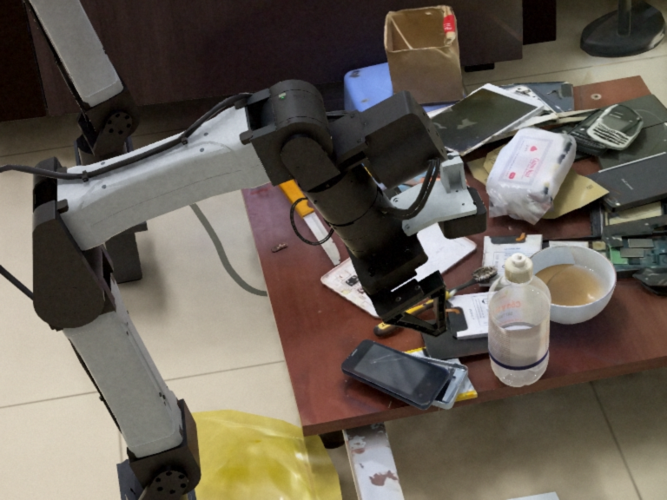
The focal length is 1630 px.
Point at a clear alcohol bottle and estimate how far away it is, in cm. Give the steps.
Position in the image: (528, 338)
Endpoints: (488, 331), (549, 331)
Size in the image = 549 - 488 = 61 px
Actual size: about 6.8 cm
Depth = focal length * actual size / size in the image = 1630 * 6.8 / 61 = 181.7 cm
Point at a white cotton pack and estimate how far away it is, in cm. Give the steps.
Position in the image: (520, 178)
Endpoints: (495, 163), (559, 187)
Size in the image = sqrt((559 - 495)^2 + (187 - 163)^2) = 68 px
Actual size: about 8.8 cm
Depth = focal length * actual size / size in the image = 1630 * 8.8 / 68 = 210.9 cm
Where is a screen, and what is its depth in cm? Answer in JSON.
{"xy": [475, 114], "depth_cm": 222.0}
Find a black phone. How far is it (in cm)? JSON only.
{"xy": [412, 385], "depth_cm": 183.2}
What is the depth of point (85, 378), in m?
2.133
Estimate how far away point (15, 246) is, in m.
2.377
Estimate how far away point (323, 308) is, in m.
1.980
